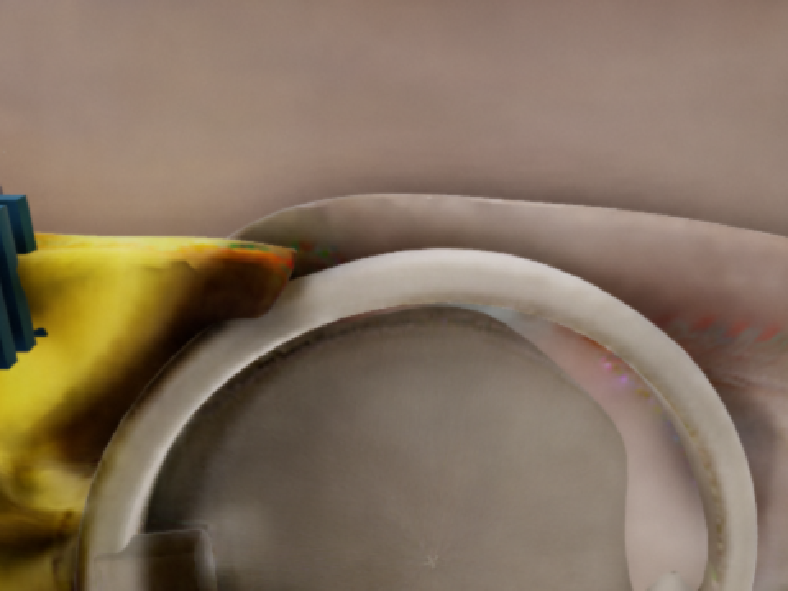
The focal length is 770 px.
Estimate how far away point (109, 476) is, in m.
0.098
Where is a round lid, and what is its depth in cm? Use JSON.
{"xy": [427, 460], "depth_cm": 11.2}
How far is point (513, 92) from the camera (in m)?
0.108
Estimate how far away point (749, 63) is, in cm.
10.7
